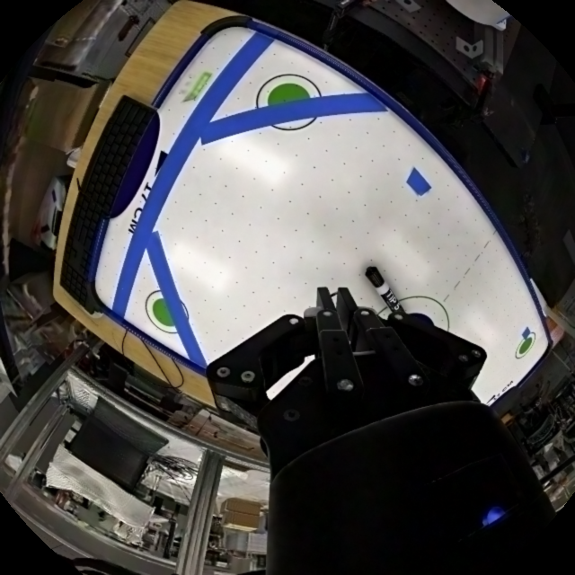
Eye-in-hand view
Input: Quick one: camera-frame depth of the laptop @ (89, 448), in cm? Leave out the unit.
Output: 58.1
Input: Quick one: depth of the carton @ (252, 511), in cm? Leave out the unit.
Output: 93.5
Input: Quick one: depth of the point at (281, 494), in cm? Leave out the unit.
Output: 4.1
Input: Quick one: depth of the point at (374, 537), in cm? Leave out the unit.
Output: 2.1
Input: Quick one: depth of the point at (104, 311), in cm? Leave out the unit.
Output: 33.5
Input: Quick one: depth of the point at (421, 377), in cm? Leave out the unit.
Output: 7.3
